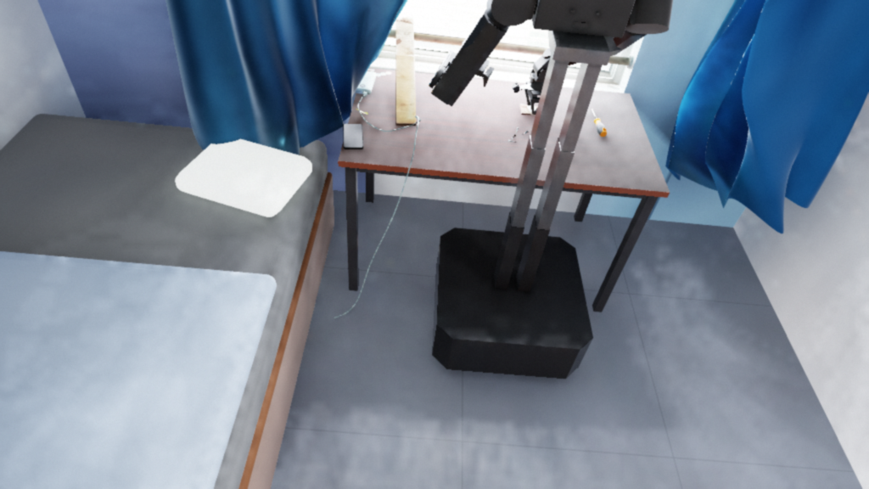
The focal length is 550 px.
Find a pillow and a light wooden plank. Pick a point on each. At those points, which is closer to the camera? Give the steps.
Pillow: at (253, 167), depth ≈ 203.4 cm
Light wooden plank: at (408, 65), depth ≈ 227.6 cm
Depths: 203.4 < 227.6
Closer to the camera: pillow
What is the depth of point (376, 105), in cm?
224.5
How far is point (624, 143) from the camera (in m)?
2.215
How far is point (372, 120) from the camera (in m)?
2.166
